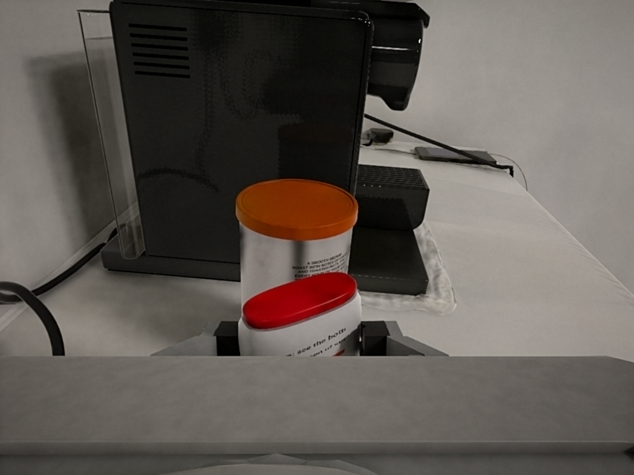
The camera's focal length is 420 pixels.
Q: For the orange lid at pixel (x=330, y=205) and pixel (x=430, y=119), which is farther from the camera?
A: Pixel (x=430, y=119).
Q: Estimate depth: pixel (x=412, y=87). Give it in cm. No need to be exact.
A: About 33 cm from the camera.
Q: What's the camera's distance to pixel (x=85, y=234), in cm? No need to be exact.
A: Around 44 cm.
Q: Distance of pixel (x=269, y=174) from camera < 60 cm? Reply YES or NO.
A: YES
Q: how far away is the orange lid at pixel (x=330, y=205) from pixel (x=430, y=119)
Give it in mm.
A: Estimated: 697 mm.
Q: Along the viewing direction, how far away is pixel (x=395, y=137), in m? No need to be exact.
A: Depth: 0.90 m.
